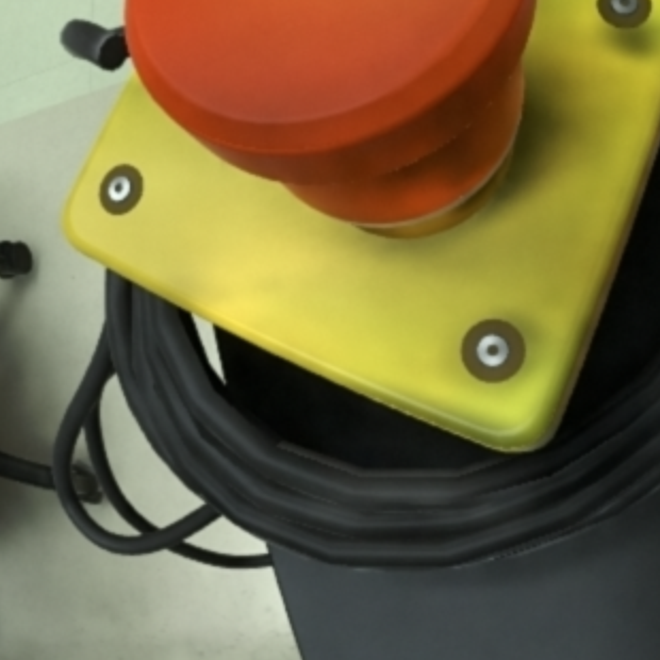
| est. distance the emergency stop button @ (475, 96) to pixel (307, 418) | 5 inches |
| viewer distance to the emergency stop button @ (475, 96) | 2 inches |
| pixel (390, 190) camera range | 3 inches |
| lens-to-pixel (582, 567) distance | 6 inches |
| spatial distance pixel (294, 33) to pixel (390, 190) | 1 inch |
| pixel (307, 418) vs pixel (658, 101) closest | pixel (658, 101) |
